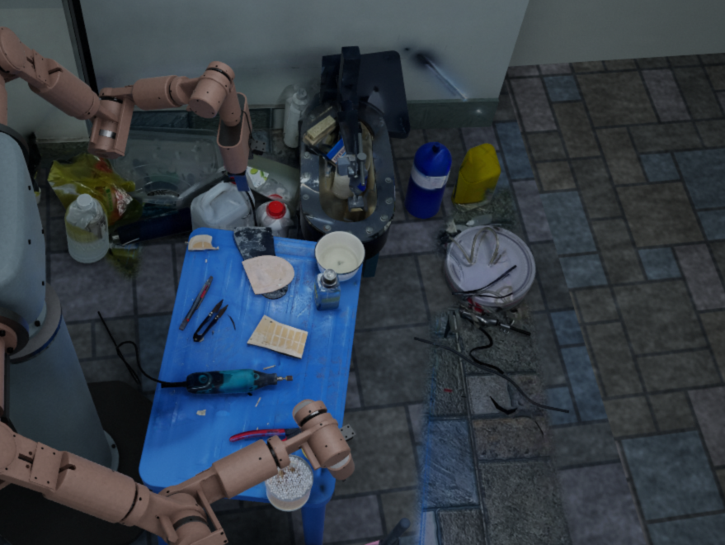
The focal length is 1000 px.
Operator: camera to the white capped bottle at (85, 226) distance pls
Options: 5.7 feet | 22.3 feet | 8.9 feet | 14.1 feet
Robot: 8.9 feet
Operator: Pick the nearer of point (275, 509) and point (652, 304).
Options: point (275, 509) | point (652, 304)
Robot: point (275, 509)
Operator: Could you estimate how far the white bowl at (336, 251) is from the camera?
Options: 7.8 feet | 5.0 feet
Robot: 7.8 feet
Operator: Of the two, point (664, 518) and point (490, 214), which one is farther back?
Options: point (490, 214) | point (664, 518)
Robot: point (490, 214)
